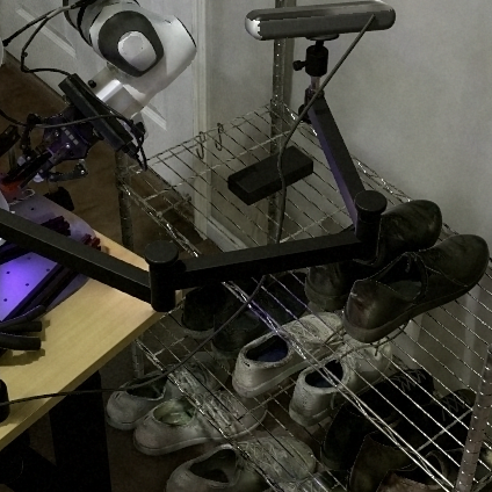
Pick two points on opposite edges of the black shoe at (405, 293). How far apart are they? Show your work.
Real size: about 9.8 cm
Opposite edges: (389, 264), (418, 315)
Size in pixels = sqrt((418 - 389)^2 + (315 - 264)^2) = 59 px
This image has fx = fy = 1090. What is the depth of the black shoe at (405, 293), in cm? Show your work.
Depth = focal length * real size / size in pixels = 1090 * 9.8 / 59 = 181.1 cm
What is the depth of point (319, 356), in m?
2.290
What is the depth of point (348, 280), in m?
1.799
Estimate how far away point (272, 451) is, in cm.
219.9
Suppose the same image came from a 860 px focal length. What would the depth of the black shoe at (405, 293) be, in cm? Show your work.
Depth = focal length * real size / size in pixels = 860 * 9.8 / 59 = 142.8 cm
